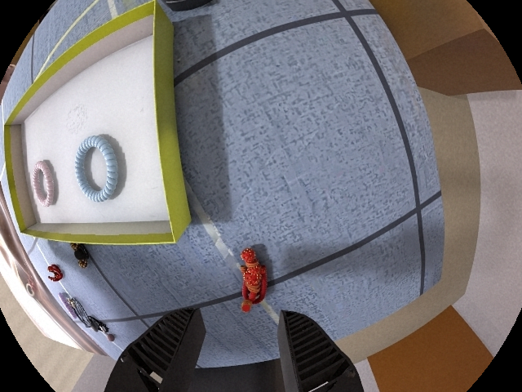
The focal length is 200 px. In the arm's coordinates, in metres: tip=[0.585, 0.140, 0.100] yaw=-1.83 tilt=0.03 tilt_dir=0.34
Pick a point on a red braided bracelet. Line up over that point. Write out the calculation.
Red braided bracelet: at (249, 281)
Where the gripper would land: (248, 259)
Offset right in the image: about 0.003 m
Offset up in the image: about -0.010 m
Image right, in the arm's axes = (cos(yaw), sin(yaw)) = (cos(-1.83), sin(-1.83)) = (-0.256, -0.967)
Image up, in the arm's axes = (-sin(yaw), cos(yaw)) = (0.967, -0.256)
Move = offset right * image right + offset up * image up = 0.003 * (-0.256, -0.967) + (-0.010) * (0.967, -0.256) = (-0.010, 0.000) m
New position = tip + move = (0.585, 0.140) + (-0.010, 0.000) = (0.575, 0.140) m
Distance to move = sqrt((-0.010)^2 + 0.000^2) = 0.010 m
Already lined up (within 0.02 m)? 0.010 < 0.02, so yes
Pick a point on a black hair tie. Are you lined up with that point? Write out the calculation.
Black hair tie: at (92, 327)
Where the gripper would land: (248, 259)
Offset right in the image: about -0.274 m
Offset up in the image: about -0.175 m
Image right, in the arm's axes = (cos(yaw), sin(yaw)) = (cos(-1.83), sin(-1.83)) = (-0.256, -0.967)
Image up, in the arm's axes = (-sin(yaw), cos(yaw)) = (0.967, -0.256)
Move = offset right * image right + offset up * image up = -0.274 * (-0.256, -0.967) + (-0.175) * (0.967, -0.256) = (-0.099, 0.310) m
New position = tip + move = (0.585, 0.140) + (-0.099, 0.310) = (0.486, 0.450) m
Distance to move = sqrt((-0.099)^2 + 0.310^2) = 0.325 m
Lined up (within 0.02 m)? 0.325 >= 0.02, so no
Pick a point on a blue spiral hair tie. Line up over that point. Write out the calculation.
Blue spiral hair tie: at (103, 143)
Where the gripper would land: (248, 259)
Offset right in the image: about -0.110 m
Offset up in the image: about 0.095 m
Image right, in the arm's axes = (cos(yaw), sin(yaw)) = (cos(-1.83), sin(-1.83)) = (-0.256, -0.967)
Image up, in the arm's axes = (-sin(yaw), cos(yaw)) = (0.967, -0.256)
Move = offset right * image right + offset up * image up = -0.110 * (-0.256, -0.967) + 0.095 * (0.967, -0.256) = (0.120, 0.082) m
New position = tip + move = (0.585, 0.140) + (0.120, 0.082) = (0.705, 0.222) m
Distance to move = sqrt(0.120^2 + 0.082^2) = 0.145 m
Already lined up (within 0.02 m)? 0.145 >= 0.02, so no
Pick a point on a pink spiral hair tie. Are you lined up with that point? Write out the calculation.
Pink spiral hair tie: at (46, 171)
Where the gripper would land: (248, 259)
Offset right in the image: about -0.222 m
Offset up in the image: about 0.080 m
Image right, in the arm's axes = (cos(yaw), sin(yaw)) = (cos(-1.83), sin(-1.83)) = (-0.256, -0.967)
Image up, in the arm's axes = (-sin(yaw), cos(yaw)) = (0.967, -0.256)
Move = offset right * image right + offset up * image up = -0.222 * (-0.256, -0.967) + 0.080 * (0.967, -0.256) = (0.134, 0.194) m
New position = tip + move = (0.585, 0.140) + (0.134, 0.194) = (0.719, 0.334) m
Distance to move = sqrt(0.134^2 + 0.194^2) = 0.236 m
Lined up (within 0.02 m)? 0.236 >= 0.02, so no
